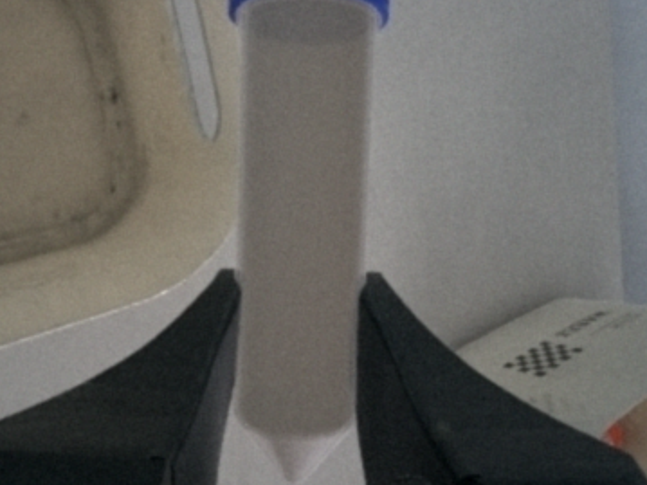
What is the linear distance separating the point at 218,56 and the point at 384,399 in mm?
141

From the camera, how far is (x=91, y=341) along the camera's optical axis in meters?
0.293

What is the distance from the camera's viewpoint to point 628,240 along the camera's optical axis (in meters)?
0.521

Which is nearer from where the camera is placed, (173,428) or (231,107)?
(173,428)

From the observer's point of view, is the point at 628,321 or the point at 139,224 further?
the point at 628,321

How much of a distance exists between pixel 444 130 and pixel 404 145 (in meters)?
0.041

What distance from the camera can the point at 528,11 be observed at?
445mm

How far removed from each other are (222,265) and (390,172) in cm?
14.3

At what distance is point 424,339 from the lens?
93mm

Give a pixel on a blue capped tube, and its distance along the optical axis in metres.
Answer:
[309,256], 0.102 metres

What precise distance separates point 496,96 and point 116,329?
13.36 inches

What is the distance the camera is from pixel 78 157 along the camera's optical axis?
0.919ft

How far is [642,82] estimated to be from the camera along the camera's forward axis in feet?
1.590

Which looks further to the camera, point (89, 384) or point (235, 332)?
point (235, 332)

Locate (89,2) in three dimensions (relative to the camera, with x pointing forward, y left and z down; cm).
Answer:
(27.2, 12.6, -12.9)

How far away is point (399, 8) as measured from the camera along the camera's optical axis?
1.244 feet

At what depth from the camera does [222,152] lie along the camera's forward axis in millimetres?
200

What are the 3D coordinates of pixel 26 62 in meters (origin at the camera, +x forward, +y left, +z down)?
(0.264, 0.156, -0.094)
